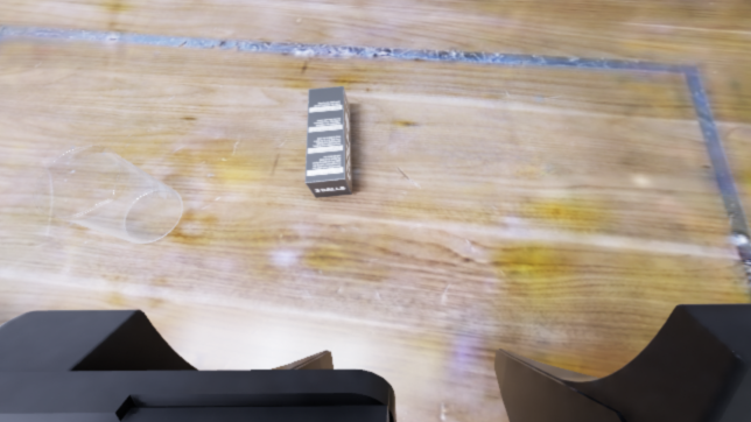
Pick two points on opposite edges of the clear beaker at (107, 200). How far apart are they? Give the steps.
Actual span ≈ 7.5 cm
Endpoints: (98, 230), (121, 157)
Span in pixels = sqrt((121 - 98)^2 + (230 - 157)^2) = 77 px
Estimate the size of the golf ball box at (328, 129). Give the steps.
Actual span ≈ 13.4 cm
Endpoints: (328, 87), (328, 197)
Span in pixels = 197 - 87 = 110 px
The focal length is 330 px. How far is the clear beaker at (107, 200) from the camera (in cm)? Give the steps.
Distance = focal length * actual span / span in pixels = 330 * 7.5 / 77 = 32.1 cm
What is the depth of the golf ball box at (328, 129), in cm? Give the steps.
Distance = focal length * actual span / span in pixels = 330 * 13.4 / 110 = 40.2 cm
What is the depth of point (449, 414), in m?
0.299
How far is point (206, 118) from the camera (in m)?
0.440
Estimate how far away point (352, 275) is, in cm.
35.1
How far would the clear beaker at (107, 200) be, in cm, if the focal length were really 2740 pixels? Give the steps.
Distance = focal length * actual span / span in pixels = 2740 * 7.5 / 77 = 266.9 cm
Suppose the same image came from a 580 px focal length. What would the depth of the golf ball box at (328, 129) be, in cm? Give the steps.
Distance = focal length * actual span / span in pixels = 580 * 13.4 / 110 = 70.7 cm
